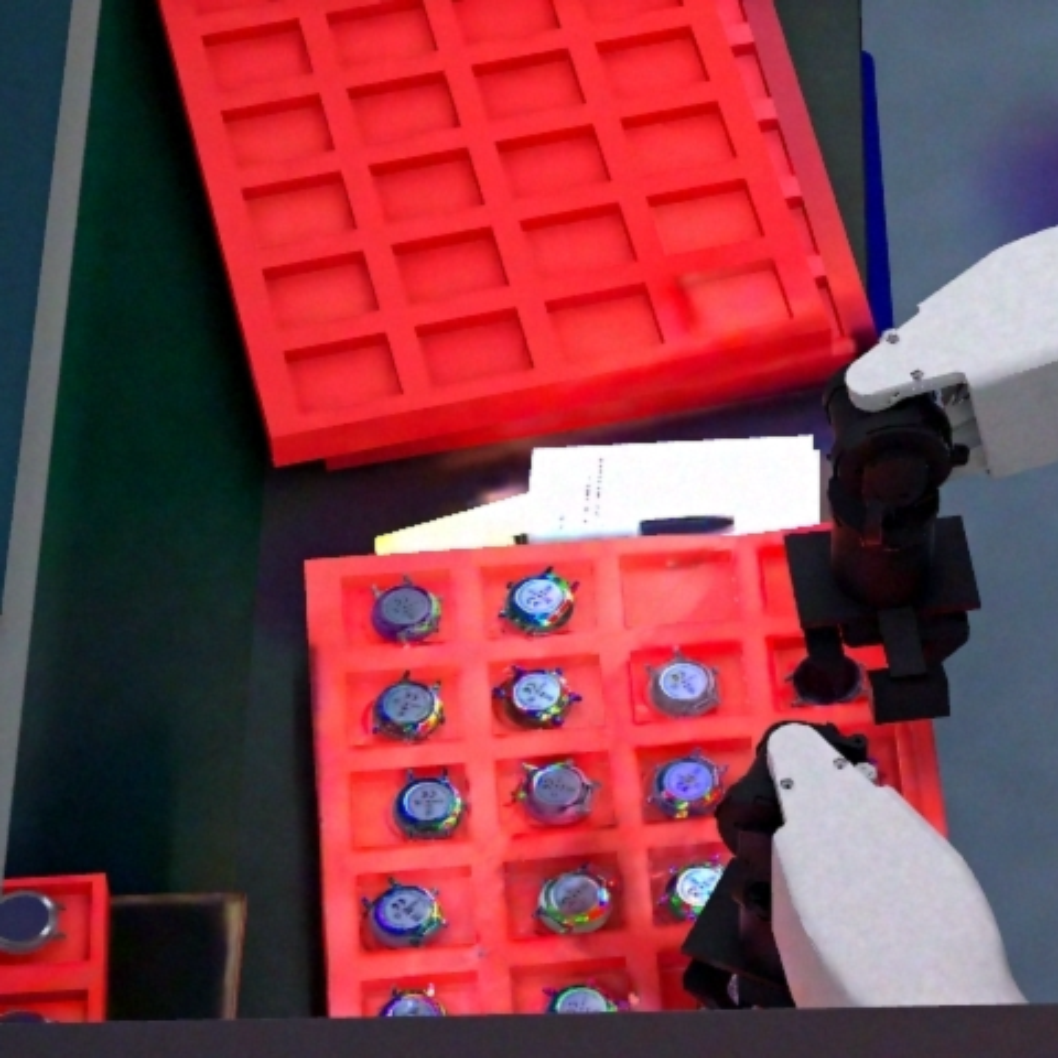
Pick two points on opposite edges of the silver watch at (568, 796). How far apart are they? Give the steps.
Actual span ≈ 4.6 cm
Endpoints: (526, 777), (594, 808)
Apparent span = √((594 − 526)² + (808 − 777)²) = 75 px
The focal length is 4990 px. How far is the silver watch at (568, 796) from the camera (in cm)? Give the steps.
Distance = focal length × actual span ÷ apparent span = 4990 × 4.6 ÷ 75 = 306.1 cm
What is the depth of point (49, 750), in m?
3.061
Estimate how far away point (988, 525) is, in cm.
420.8
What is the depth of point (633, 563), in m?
3.055
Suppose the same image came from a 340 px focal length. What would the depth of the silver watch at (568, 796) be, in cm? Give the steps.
Distance = focal length × actual span ÷ apparent span = 340 × 4.6 ÷ 75 = 20.9 cm
